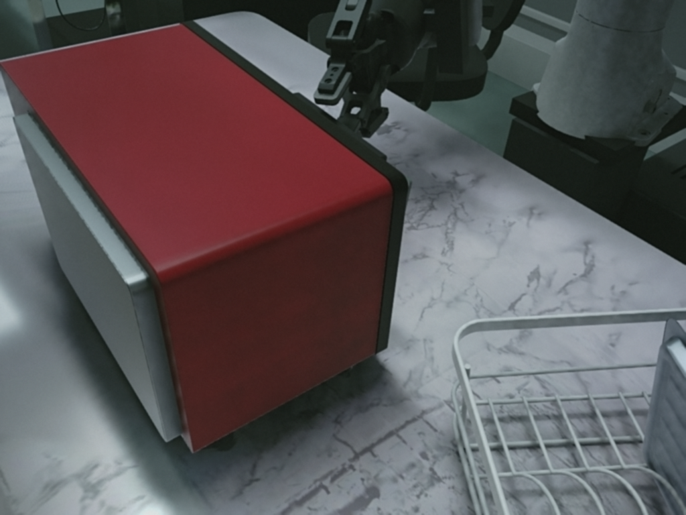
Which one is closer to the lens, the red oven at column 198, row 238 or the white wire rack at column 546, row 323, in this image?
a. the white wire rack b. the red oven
b
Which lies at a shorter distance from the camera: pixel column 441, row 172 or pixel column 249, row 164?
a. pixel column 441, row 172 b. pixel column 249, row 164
b
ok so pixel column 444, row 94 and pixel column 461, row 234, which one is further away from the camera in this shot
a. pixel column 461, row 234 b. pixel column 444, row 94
b
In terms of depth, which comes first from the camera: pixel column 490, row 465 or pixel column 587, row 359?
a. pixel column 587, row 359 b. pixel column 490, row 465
b
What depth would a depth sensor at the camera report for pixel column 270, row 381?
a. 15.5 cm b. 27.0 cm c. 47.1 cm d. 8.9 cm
c
